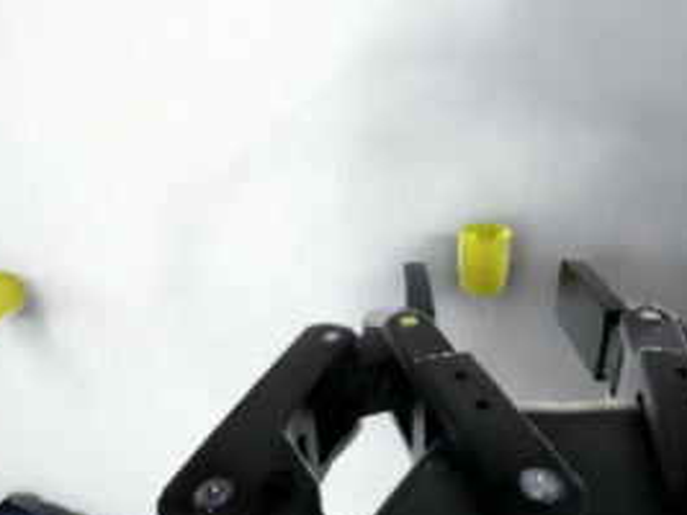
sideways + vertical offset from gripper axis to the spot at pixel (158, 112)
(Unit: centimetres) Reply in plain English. 11.9 cm left and 5.1 cm up in the gripper's own frame.
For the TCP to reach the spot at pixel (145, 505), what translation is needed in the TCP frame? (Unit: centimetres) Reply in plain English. 15.5 cm left, 14.1 cm down and 3.5 cm forward in the hand's frame.
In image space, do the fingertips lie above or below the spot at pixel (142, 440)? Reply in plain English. In the shot, the fingertips are above the spot at pixel (142, 440).
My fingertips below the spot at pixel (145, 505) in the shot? No.
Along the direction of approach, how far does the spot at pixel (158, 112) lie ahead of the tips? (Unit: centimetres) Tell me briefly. Close to 3.9 cm.
